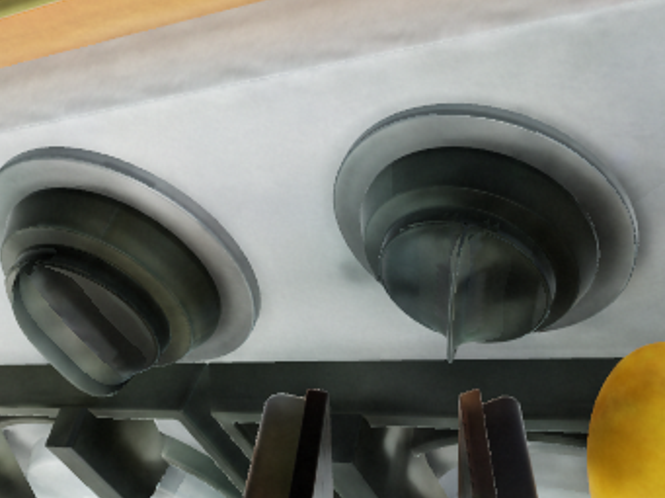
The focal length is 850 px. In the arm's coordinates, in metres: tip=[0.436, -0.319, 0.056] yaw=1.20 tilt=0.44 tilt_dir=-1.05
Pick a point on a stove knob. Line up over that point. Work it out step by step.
Stove knob: pixel (467, 249)
Spot straight below the gripper: (447, 276)
Gap right in the image ~ 0.002 m
Gap up in the image ~ 0.006 m
Image right, in the arm's axes = (cos(yaw), sin(yaw)) = (cos(1.20), sin(1.20)) = (0.362, 0.932)
Image up, in the arm's axes = (-sin(yaw), cos(yaw)) = (-0.932, 0.362)
Move = gap right * image right + gap up * image up = 0.002 * (0.362, 0.932) + 0.006 * (-0.932, 0.362) = (-0.005, 0.004) m
Goal = tip + move = (0.436, -0.319) + (-0.005, 0.004) = (0.431, -0.315) m
Distance to move = sqrt((-0.005)**2 + 0.004**2) = 0.006 m
Lined up before the move (within 0.02 m)? 0.006 < 0.02, so yes
